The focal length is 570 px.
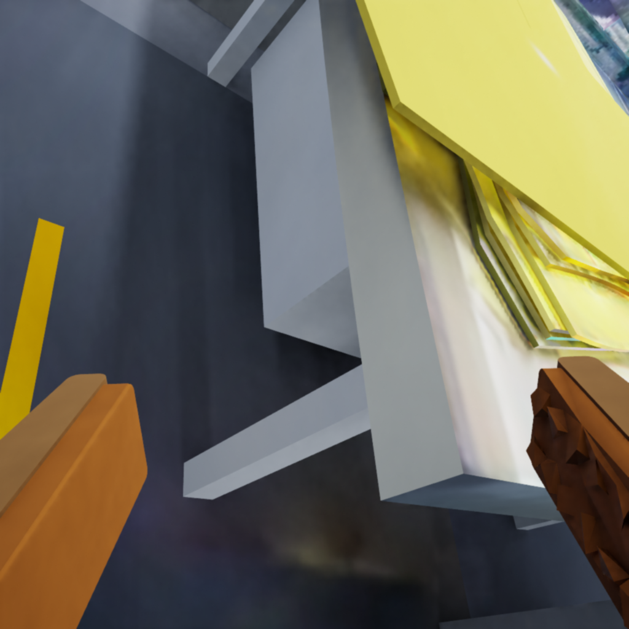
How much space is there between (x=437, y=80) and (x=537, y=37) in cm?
31.6

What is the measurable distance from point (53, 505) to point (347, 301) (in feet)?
3.55

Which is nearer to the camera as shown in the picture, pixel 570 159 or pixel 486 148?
pixel 486 148

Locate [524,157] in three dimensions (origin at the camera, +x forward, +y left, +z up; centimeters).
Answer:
(30.5, -11.2, 8.4)

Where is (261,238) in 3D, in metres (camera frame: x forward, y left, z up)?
(1.290, 0.118, 0.172)

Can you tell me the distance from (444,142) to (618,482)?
21.9 cm

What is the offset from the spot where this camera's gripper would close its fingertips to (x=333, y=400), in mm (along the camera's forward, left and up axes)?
(703, -23, -103)

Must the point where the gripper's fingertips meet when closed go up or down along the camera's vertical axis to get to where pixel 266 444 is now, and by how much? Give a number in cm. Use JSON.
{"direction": "down", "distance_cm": 18.2}

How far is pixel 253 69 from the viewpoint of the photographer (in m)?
1.59

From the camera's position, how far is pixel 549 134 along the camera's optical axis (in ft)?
1.21

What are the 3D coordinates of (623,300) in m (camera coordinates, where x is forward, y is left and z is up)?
(0.357, -0.193, 0.009)

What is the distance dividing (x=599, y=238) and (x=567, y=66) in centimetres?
30.1

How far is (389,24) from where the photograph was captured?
257 millimetres

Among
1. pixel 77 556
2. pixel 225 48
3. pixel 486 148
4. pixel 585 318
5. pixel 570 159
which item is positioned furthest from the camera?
pixel 225 48

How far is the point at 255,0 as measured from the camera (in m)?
1.50

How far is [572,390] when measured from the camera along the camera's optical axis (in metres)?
0.06

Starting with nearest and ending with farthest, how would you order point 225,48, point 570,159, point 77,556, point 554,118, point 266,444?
point 77,556
point 570,159
point 554,118
point 266,444
point 225,48

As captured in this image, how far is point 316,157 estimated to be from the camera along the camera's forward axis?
1.21 metres

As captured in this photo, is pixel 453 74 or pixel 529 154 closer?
pixel 453 74

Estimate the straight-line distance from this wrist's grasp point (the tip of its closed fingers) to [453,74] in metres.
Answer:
0.27

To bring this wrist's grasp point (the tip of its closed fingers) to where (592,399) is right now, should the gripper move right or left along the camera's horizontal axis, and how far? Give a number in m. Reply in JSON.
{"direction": "right", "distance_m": 0.024}

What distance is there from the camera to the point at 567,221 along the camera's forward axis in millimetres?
303

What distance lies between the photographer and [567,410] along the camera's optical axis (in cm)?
5.5

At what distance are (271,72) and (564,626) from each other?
1.41m

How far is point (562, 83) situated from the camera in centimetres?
48.7

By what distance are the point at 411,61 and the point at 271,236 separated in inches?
39.91

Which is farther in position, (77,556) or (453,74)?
(453,74)
